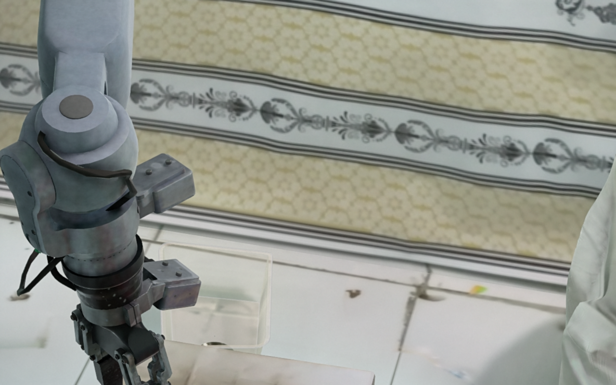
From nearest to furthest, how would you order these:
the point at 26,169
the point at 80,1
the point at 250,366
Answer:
the point at 26,169
the point at 80,1
the point at 250,366

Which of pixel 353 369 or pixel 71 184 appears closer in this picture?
pixel 71 184

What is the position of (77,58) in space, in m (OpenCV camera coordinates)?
(-0.184, -0.107, 1.540)

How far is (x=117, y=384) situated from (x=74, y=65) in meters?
0.330

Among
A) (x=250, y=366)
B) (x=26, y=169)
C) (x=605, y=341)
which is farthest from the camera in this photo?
(x=250, y=366)

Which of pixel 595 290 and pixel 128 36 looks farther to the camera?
pixel 595 290

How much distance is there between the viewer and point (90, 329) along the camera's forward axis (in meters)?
1.660

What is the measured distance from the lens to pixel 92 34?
1.555 metres

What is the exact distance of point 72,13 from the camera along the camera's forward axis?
1.571m

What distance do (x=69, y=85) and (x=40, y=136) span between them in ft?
0.179

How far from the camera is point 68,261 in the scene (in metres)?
1.577

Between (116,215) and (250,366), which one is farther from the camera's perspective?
(250,366)

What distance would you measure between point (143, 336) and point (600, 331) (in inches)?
17.20

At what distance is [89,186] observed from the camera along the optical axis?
1.499 metres

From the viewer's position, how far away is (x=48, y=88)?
1.582 m

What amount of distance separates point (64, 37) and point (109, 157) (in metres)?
0.121

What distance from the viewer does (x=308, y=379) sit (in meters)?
1.891

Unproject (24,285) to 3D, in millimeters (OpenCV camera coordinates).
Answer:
(-240, 78, 1631)

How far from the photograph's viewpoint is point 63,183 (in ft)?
4.903

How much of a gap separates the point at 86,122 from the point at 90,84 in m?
0.046

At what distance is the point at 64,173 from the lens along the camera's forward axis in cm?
149.0

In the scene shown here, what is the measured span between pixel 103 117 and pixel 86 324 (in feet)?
0.783

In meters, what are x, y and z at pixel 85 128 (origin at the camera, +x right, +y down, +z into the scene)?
(-0.171, -0.049, 1.485)
